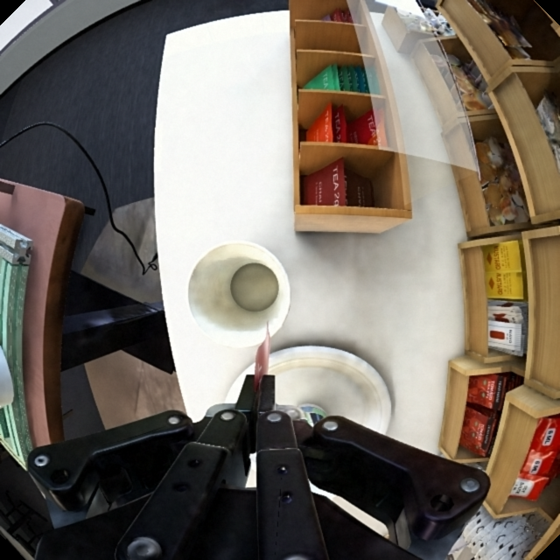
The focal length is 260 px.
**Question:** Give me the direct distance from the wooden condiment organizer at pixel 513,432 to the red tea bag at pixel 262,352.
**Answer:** 288 mm

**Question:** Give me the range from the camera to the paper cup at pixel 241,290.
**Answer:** 315 mm

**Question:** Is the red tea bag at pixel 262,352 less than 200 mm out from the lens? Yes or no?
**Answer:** Yes

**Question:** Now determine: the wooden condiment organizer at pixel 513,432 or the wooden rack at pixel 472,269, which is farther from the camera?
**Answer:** The wooden rack

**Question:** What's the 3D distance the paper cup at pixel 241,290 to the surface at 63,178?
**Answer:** 1806 mm

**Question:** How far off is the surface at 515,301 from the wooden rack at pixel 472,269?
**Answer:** 76 mm

